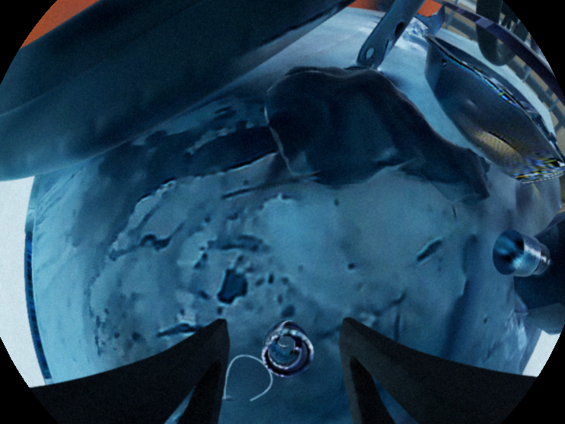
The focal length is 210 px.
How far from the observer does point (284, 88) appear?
0.13 meters

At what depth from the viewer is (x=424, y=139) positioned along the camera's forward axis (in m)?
0.11

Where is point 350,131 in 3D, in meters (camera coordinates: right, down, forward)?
(0.038, -0.046, 0.110)

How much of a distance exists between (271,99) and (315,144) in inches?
1.93

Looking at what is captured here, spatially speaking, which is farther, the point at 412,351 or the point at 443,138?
the point at 443,138

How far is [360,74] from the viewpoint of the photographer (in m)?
0.13

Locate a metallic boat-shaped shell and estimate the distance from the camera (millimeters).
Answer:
[471, 98], 111 millimeters

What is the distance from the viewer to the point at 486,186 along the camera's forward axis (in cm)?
10.7

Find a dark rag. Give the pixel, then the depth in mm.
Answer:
(340, 107), 116 mm

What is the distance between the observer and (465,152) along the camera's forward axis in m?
0.11

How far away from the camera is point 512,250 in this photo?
0.07m

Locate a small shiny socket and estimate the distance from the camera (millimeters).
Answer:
[287, 359], 67 millimeters

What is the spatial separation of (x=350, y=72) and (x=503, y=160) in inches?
6.43

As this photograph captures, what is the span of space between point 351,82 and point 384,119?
0.130ft

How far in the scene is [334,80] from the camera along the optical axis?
131 millimetres

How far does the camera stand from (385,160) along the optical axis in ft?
0.34

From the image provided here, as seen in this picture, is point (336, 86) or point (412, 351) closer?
point (412, 351)

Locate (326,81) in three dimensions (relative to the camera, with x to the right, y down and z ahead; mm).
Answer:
(32, -93, 130)

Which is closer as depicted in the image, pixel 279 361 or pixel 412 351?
pixel 412 351

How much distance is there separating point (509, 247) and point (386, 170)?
9.3 centimetres
